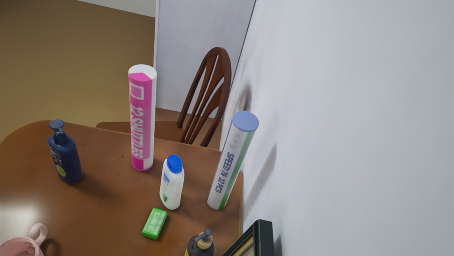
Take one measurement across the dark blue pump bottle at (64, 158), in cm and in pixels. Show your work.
Actual size ~ 8.1 cm
Opposite edges: (53, 162), (78, 154)
Apparent size = sqrt((78 - 53)**2 + (162 - 154)**2) = 26 px
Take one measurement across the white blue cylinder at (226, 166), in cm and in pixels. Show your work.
Actual size ~ 6.4 cm
Opposite edges: (218, 164), (239, 171)
Apparent size = sqrt((239 - 218)**2 + (171 - 164)**2) = 22 px
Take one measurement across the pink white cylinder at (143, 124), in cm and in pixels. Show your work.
Actual size ~ 6.9 cm
Opposite edges: (130, 124), (154, 124)
Apparent size = 154 - 130 = 24 px
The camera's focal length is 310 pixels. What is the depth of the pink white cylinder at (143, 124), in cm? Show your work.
Depth = focal length * actual size / apparent size = 310 * 6.9 / 24 = 89.1 cm
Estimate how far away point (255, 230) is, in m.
0.608
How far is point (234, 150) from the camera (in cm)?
78.3
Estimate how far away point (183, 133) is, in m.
1.581
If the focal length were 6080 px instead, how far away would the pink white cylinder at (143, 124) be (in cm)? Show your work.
Depth = focal length * actual size / apparent size = 6080 * 6.9 / 24 = 1748.0 cm
